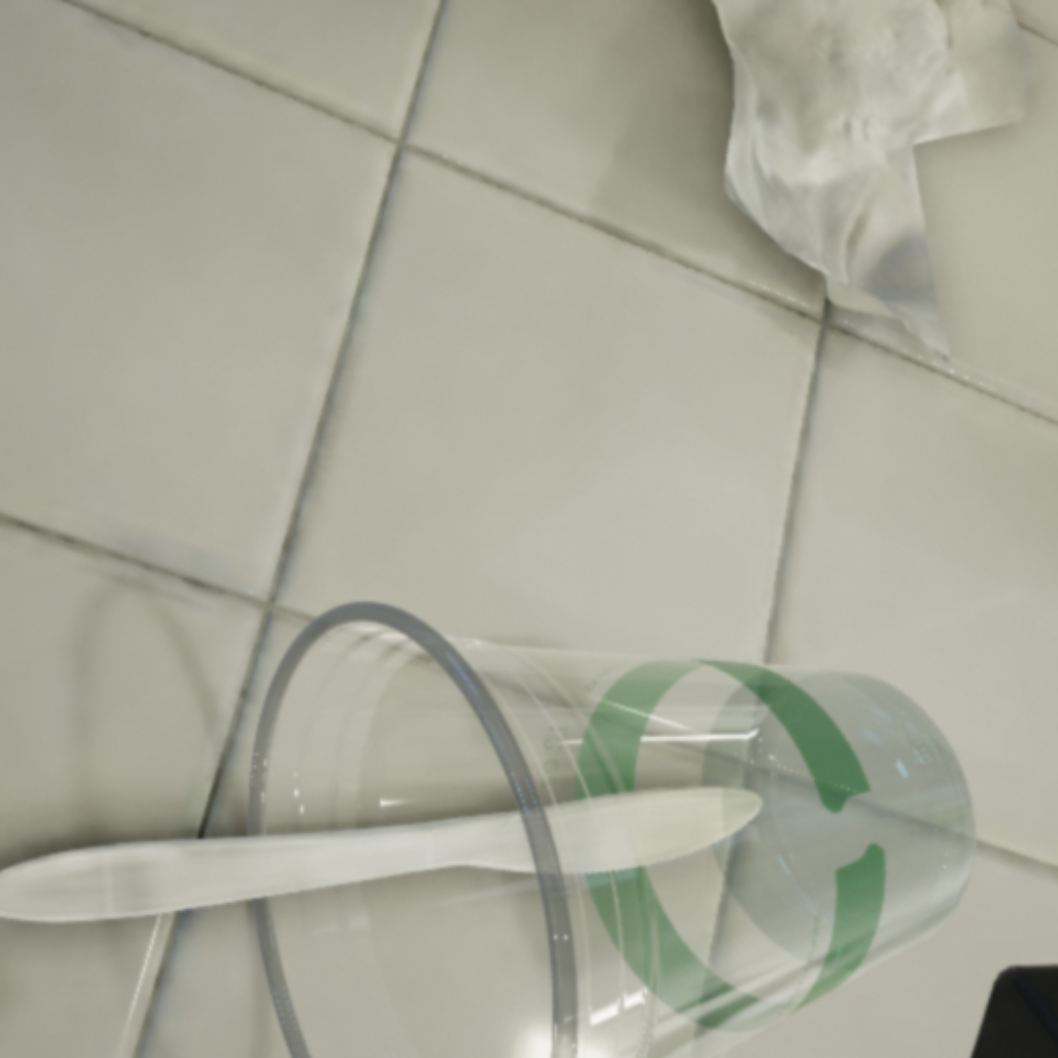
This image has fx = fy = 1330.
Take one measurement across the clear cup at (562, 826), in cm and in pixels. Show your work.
Physical size: about 8.1 cm
Edges: (422, 620), (718, 1055)
Size in pixels = sqrt((718 - 422)^2 + (1055 - 620)^2) = 526 px
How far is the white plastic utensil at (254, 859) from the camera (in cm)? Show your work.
Physical size: about 1.1 cm
Edges: (252, 837), (258, 897)
Size in pixels = sqrt((258 - 252)^2 + (897 - 837)^2) = 60 px
Depth = focal length * physical size / size in pixels = 1330 * 1.1 / 60 = 24.4 cm
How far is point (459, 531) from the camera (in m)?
0.28
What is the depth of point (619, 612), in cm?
28.5
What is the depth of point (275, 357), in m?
0.27
